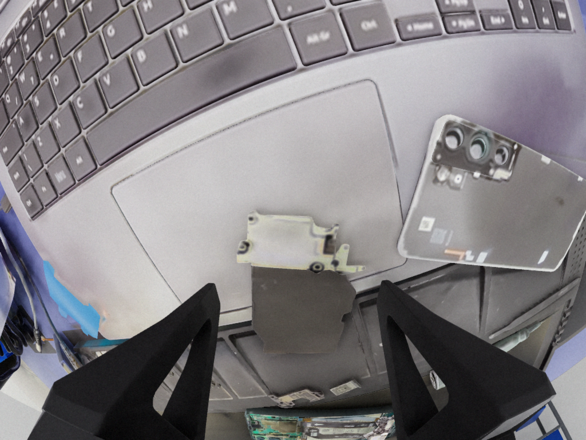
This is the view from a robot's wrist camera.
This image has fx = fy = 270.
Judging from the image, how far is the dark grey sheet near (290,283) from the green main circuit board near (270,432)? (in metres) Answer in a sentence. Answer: The direct distance between the dark grey sheet near (290,283) and the green main circuit board near (270,432) works out to 0.186 metres.
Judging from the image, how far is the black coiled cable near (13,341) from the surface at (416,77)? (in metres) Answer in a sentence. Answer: The direct distance between the black coiled cable near (13,341) and the surface at (416,77) works out to 0.429 metres.
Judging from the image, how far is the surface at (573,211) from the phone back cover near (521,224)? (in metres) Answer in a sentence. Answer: The direct distance between the surface at (573,211) and the phone back cover near (521,224) works out to 0.052 metres.
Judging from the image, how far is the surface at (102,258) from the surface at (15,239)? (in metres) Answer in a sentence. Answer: The direct distance between the surface at (102,258) and the surface at (15,239) works out to 0.137 metres.
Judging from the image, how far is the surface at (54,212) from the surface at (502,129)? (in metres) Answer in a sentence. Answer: The direct distance between the surface at (54,212) and the surface at (502,129) works out to 0.229 metres.
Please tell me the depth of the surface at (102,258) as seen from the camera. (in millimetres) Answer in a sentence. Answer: Relative to the camera, the surface at (102,258) sits at a depth of 123 millimetres.
